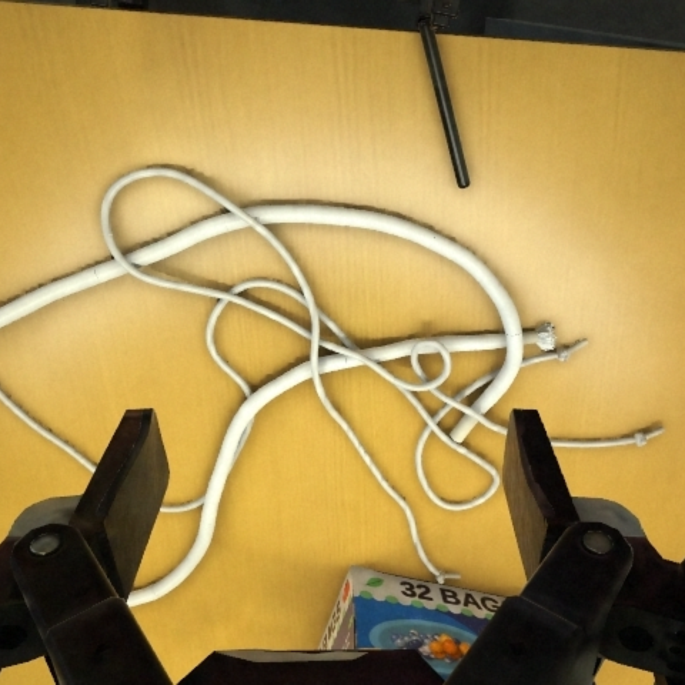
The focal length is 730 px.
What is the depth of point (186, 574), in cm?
69.9
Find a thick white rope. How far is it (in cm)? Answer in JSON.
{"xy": [229, 450], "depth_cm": 63.6}
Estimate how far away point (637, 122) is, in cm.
55.8
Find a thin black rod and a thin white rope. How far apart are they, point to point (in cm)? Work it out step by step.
Thin black rod: pixel (445, 119), depth ≈ 53.6 cm
Thin white rope: pixel (316, 326), depth ≈ 58.4 cm
Gap across the image ≈ 18.0 cm
Depth gap = 58.4 - 53.6 = 4.8 cm
Distance = sqrt(gap across the image^2 + depth gap^2) = sqrt(18.0^2 + 4.8^2) = 18.6 cm
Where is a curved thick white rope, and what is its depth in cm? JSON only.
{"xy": [383, 223], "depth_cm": 56.2}
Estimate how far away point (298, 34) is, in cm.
51.3
